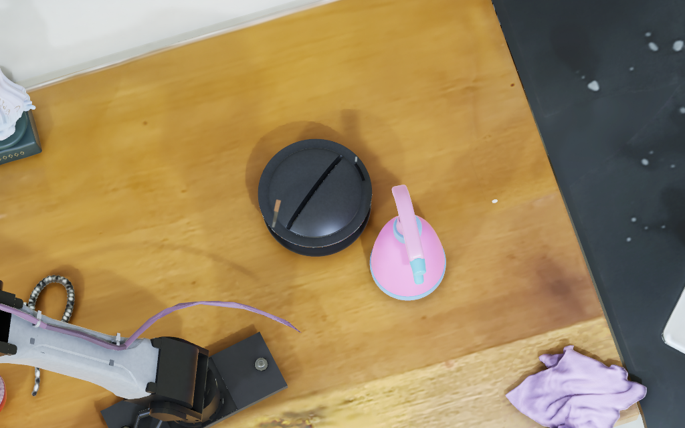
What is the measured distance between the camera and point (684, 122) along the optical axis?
2.806 meters

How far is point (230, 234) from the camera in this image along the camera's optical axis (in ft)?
9.074

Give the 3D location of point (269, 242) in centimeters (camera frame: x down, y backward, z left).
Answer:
(3.4, -276.1, 8.7)

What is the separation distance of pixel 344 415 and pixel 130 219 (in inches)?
14.06

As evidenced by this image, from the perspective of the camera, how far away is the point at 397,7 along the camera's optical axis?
2851 mm

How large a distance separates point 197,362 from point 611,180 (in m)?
0.568

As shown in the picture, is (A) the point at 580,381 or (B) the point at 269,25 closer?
(A) the point at 580,381

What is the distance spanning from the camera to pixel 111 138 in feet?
9.214

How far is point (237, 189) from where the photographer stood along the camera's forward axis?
278.3 centimetres

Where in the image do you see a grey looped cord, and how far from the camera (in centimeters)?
(61, 279), 273.5 centimeters

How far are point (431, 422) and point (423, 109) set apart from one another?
0.391 meters

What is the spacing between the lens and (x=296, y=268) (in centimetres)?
275.0

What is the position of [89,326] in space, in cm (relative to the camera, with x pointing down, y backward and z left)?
(13.4, -273.5, 30.1)

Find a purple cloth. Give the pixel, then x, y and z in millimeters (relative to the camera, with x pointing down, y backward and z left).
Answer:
(595, 398), at (214, -2652, -293)

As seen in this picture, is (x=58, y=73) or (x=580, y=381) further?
(x=58, y=73)

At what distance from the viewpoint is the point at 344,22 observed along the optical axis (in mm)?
2847

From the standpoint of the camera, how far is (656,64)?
283.0cm

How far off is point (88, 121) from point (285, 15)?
0.909ft
